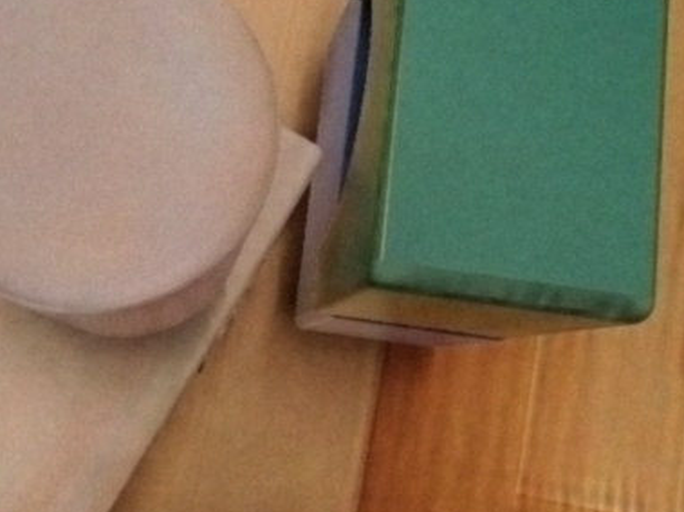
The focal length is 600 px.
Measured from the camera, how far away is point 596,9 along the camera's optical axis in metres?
0.07

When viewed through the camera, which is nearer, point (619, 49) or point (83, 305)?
point (83, 305)

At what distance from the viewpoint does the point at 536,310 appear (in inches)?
2.70

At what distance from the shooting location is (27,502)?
6.0 cm

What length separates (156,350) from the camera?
67 mm

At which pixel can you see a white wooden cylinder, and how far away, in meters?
(143, 175), 0.041 meters

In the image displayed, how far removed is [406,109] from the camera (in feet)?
0.22

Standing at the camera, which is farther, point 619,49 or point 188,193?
point 619,49

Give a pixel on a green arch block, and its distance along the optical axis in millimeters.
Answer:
(547, 76), 71 millimeters

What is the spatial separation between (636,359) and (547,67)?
8.3 cm

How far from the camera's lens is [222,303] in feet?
0.23

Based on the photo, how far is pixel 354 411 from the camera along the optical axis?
0.12 metres

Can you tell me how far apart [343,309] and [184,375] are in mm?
24

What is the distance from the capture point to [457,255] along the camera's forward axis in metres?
0.07

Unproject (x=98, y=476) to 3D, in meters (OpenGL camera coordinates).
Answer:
(-0.028, -0.026, -0.062)

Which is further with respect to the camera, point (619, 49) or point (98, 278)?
point (619, 49)

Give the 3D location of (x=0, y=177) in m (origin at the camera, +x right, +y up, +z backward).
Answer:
(-0.024, 0.006, -0.038)

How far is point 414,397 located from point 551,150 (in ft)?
0.21

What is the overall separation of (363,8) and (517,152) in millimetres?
46
